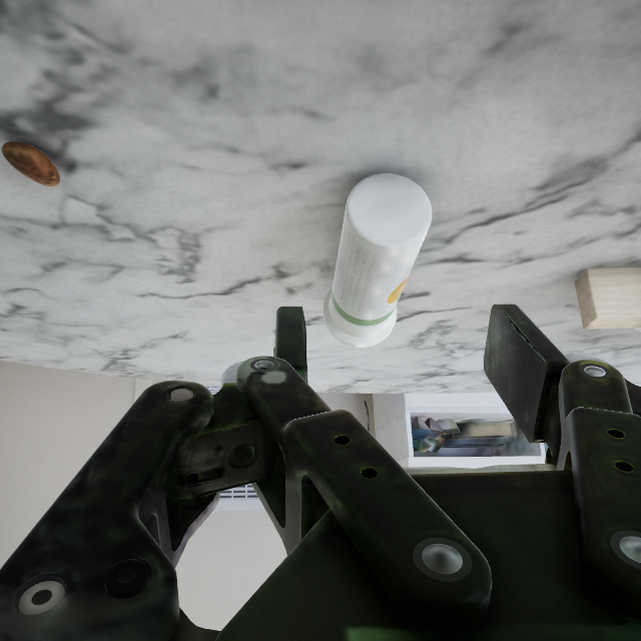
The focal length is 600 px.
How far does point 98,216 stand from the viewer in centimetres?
22.5

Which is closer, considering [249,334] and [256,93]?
[256,93]

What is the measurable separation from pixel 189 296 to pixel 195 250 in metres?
0.051

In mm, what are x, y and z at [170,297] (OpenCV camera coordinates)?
(-75, -11, 299)

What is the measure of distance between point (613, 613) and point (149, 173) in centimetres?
17.8

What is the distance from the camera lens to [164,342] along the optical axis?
0.362 meters

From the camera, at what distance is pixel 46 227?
0.231 m

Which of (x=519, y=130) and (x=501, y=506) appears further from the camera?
(x=519, y=130)

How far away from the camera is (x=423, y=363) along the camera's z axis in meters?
0.421

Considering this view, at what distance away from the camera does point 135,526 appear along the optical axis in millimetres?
83

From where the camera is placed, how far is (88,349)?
1.213 ft

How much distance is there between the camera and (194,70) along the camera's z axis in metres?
0.157

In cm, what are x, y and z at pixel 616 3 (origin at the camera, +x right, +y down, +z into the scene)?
(7.0, -7.5, 14.2)

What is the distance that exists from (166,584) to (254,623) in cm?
1.2

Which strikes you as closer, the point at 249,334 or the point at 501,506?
the point at 501,506

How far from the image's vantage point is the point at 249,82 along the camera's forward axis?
0.532 ft

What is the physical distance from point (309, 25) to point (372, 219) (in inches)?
2.59
